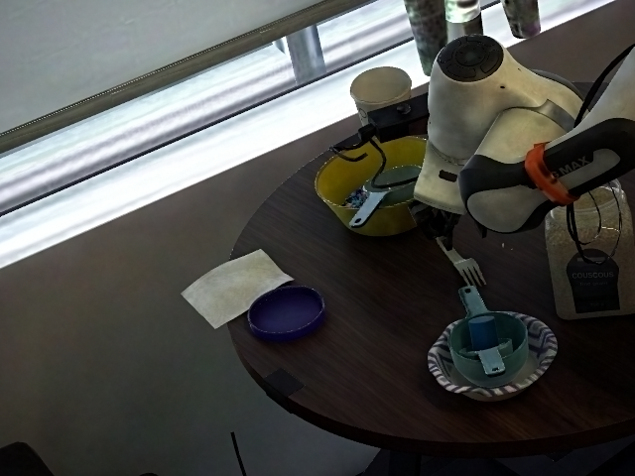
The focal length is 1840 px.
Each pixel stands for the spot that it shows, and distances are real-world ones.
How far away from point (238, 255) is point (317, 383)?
31.2 centimetres

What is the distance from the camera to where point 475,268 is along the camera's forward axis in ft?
7.493

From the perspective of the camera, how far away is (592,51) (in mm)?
3228

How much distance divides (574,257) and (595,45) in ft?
3.864

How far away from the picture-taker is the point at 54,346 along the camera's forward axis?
2.989 meters

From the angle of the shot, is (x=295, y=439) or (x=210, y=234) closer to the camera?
(x=210, y=234)

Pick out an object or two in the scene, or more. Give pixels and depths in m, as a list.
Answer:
- cream fork [463, 265]: 2.291 m
- purple lid [279, 310]: 2.306 m
- beige paper [222, 292]: 2.354 m

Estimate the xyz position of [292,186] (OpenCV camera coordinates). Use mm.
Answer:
(-35, -71, 2541)

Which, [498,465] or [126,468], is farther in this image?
[126,468]

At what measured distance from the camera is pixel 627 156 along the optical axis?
180.0 cm

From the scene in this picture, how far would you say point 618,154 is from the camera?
1.802 meters

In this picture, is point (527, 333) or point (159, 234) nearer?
point (527, 333)

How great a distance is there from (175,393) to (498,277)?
1.008 meters

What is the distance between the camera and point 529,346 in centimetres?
213.8

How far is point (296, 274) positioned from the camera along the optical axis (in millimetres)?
2367

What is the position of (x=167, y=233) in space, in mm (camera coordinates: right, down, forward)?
(-244, -7, 2991)

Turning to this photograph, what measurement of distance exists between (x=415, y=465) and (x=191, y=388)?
35.25 inches

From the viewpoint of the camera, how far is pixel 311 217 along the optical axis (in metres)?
2.469
